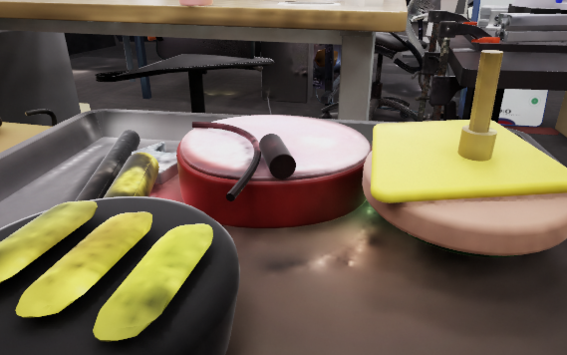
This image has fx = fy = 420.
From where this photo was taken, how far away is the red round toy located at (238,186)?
That's 181 millimeters.

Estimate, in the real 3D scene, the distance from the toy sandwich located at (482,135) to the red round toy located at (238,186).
Somewhere around 104 millimeters.

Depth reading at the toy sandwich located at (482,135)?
Roughly 169 millimeters.

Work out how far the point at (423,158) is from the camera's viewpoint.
It's about 176 millimeters away.

